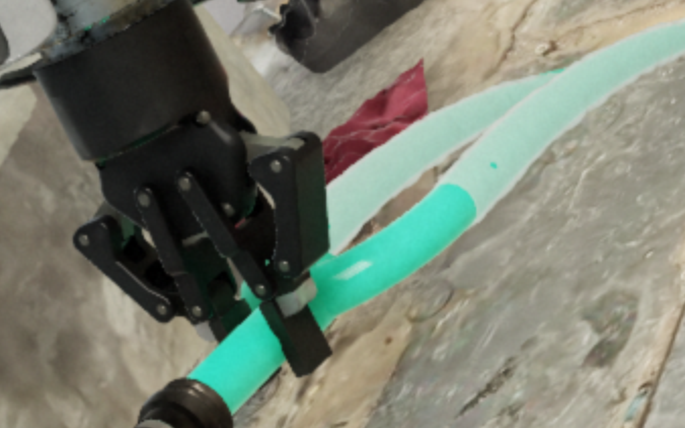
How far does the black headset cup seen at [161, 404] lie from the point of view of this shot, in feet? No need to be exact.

4 feet

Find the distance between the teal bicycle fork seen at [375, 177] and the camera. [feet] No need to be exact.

5 feet

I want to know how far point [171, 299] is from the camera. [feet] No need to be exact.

4 feet

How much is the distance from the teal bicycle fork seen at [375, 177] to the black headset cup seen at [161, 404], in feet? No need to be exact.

1 foot

